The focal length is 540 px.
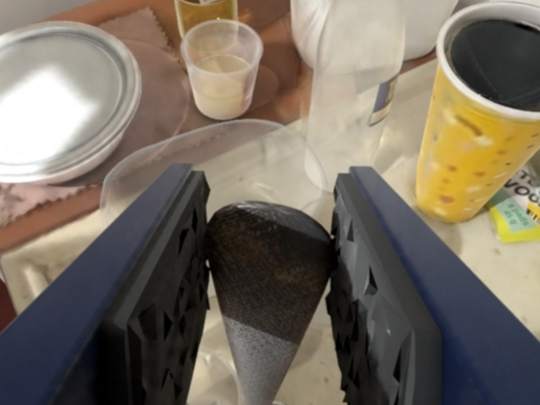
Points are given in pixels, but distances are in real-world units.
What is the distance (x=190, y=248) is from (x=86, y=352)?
35 millimetres

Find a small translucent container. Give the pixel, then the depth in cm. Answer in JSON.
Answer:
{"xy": [225, 94], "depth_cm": 53.9}

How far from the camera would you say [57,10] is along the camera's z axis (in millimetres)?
785

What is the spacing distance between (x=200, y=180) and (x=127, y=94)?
458 mm

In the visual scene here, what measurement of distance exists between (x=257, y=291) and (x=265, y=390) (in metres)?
0.042

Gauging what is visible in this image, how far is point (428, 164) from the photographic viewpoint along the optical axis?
1.572 feet

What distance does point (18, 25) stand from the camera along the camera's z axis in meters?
0.769

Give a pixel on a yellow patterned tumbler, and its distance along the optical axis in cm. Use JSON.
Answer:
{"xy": [474, 162], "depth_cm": 43.1}

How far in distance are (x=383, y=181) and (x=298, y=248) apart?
1.6cm

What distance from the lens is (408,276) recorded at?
0.050 metres

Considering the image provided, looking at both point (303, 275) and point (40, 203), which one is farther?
point (40, 203)

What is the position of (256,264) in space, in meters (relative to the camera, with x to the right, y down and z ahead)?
(-0.002, 0.010, 0.086)

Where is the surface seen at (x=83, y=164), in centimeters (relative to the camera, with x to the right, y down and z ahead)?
(-17.3, -3.5, 50.1)

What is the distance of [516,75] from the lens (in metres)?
0.452

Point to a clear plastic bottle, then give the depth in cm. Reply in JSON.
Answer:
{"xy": [369, 1], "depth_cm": 37.9}

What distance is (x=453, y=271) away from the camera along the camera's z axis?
0.161 ft

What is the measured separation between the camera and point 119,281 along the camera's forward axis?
0.046m

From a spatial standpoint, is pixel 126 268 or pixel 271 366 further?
pixel 271 366

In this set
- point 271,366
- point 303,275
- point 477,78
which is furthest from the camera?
point 477,78

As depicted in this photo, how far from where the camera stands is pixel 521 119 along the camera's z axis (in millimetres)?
374
